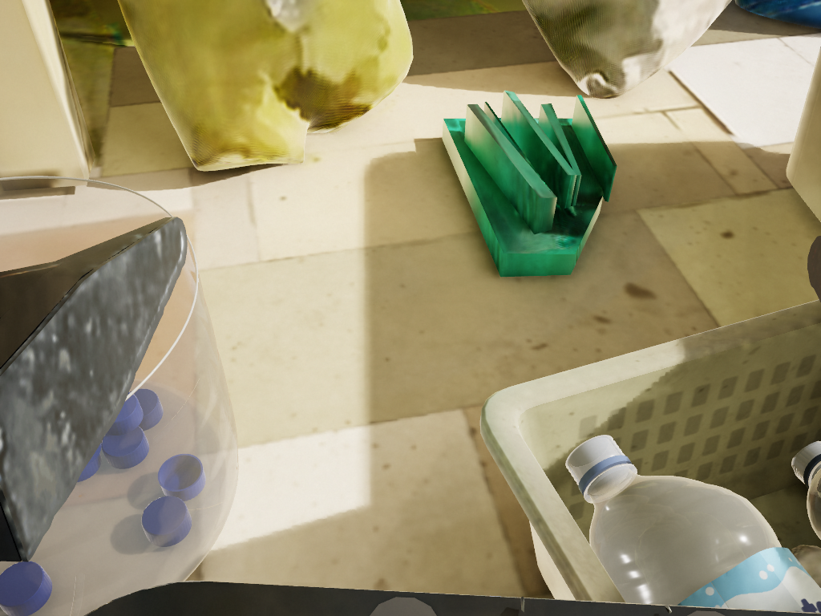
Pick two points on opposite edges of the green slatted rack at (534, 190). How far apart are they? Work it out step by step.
Actual span ≈ 14.3 cm
Edge pixels: (472, 209), (609, 151)
Apparent span = √((609 − 472)² + (209 − 151)²) = 149 px
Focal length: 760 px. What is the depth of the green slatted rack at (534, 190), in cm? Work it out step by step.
Distance = focal length × actual span ÷ apparent span = 760 × 14.3 ÷ 149 = 72.9 cm
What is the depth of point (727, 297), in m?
0.677
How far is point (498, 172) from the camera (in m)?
0.739
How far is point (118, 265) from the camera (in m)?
0.100
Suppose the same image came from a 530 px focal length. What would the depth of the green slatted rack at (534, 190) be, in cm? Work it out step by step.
Distance = focal length × actual span ÷ apparent span = 530 × 14.3 ÷ 149 = 50.9 cm
